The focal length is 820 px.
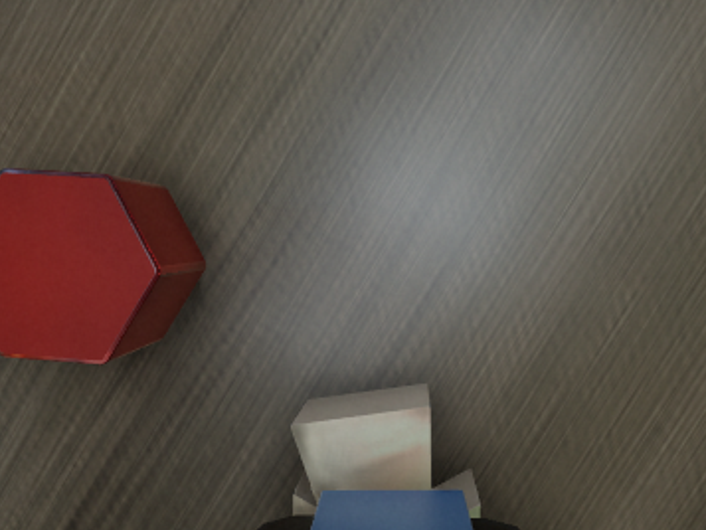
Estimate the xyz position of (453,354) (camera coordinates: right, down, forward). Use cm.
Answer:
(2.6, 2.3, 21.0)

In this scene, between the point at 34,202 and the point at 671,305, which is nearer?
the point at 34,202

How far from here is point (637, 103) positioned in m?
0.204

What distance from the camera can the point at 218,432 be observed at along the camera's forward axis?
8.44 inches

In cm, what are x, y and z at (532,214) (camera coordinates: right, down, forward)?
(4.6, -1.3, 20.7)

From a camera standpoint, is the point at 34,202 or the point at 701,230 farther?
the point at 701,230

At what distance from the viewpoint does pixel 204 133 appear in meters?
0.212

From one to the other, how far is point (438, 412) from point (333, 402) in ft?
0.095

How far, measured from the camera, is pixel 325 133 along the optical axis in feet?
0.688

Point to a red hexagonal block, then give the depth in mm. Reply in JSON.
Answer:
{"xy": [74, 256], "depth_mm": 173}

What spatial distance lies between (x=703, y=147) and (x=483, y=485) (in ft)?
0.339

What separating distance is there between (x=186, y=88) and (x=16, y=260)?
64 millimetres

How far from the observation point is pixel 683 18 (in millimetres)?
203

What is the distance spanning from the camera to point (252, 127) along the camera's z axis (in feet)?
0.692

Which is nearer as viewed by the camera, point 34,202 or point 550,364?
point 34,202

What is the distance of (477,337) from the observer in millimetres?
209

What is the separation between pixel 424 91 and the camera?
208 mm

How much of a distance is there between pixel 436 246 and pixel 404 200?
0.046ft
